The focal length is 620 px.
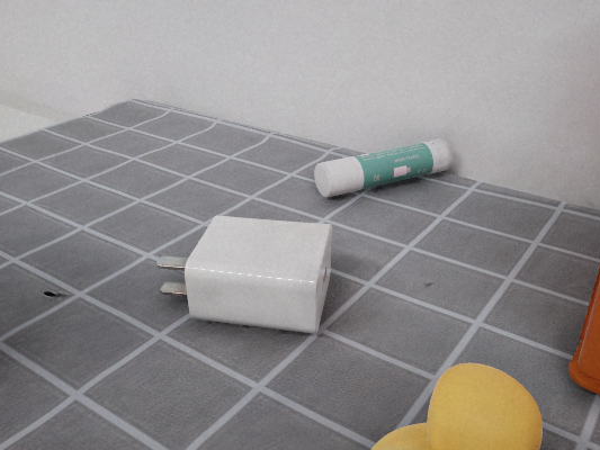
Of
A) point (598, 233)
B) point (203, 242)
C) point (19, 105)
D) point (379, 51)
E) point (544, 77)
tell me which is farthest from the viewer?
point (19, 105)

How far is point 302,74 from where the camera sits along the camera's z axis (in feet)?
1.369

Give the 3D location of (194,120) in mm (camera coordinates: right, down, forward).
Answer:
(-78, -77, 453)

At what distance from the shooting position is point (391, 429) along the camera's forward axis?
0.194 metres

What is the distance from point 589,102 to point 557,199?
0.057m

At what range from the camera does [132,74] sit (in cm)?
51.3

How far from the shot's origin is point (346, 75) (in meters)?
0.399

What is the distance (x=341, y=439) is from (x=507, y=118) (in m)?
0.229

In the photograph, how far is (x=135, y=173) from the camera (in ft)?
1.213

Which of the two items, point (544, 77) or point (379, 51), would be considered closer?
point (544, 77)

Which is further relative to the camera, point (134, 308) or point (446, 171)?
point (446, 171)

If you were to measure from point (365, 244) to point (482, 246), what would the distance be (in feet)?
0.182

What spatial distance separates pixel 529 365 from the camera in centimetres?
22.2

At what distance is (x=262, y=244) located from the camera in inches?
9.39

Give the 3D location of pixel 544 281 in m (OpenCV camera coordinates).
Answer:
(0.105, 0.025, 0.270)

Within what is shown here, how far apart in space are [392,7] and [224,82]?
0.147 metres

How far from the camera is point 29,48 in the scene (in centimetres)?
58.1
